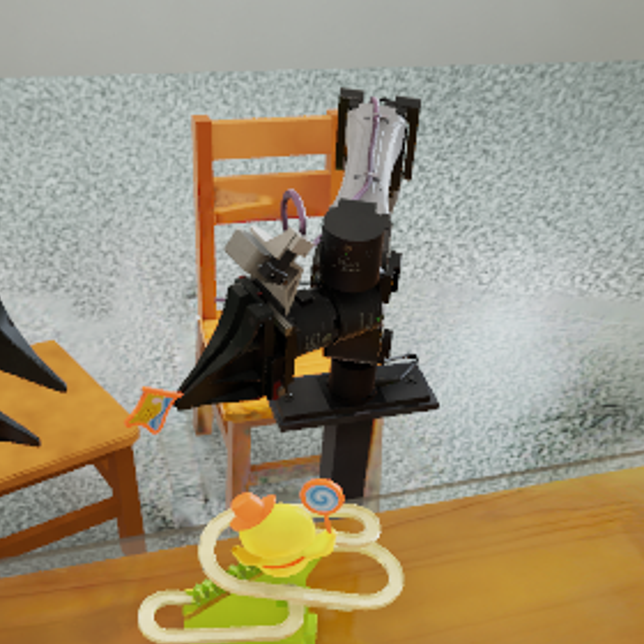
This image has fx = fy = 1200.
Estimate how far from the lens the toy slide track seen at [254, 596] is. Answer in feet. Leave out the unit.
4.1
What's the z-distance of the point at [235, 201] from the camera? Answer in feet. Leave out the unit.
6.8
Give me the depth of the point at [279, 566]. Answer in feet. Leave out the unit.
3.9
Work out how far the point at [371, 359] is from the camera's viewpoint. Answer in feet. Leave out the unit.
5.1
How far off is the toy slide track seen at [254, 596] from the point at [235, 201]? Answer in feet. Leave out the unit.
3.1
